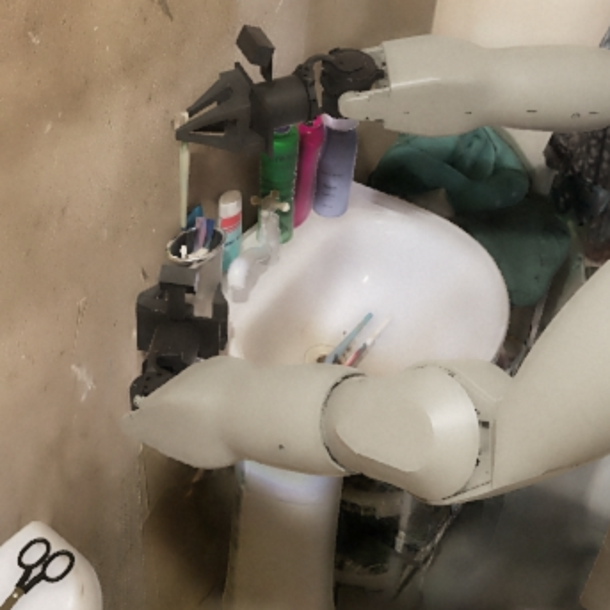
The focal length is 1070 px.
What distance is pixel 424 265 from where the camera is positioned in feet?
5.295

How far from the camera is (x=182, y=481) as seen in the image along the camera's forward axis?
1.734 metres

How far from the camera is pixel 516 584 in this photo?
215.0cm

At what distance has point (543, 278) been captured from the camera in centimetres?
174.1

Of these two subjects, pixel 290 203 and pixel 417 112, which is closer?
pixel 417 112

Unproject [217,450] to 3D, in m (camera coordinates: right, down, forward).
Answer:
(-0.088, 0.148, 1.082)

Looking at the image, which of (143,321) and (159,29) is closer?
(159,29)

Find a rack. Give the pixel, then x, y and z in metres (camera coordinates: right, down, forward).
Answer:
(411,545), at (0.205, 0.461, 2.062)

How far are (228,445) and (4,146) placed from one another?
0.367 m

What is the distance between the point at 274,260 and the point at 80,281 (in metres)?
0.348

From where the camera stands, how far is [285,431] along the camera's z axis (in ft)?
3.192

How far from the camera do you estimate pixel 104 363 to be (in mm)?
1366

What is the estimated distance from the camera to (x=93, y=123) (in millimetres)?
1138

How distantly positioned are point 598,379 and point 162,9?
26.38 inches

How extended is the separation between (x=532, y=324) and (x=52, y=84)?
1.226 meters

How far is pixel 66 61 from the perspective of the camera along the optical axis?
1.058m

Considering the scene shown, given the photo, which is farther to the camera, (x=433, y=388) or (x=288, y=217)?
(x=288, y=217)

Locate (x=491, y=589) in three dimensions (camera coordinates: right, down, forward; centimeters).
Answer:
(37.0, 56.4, 213.6)
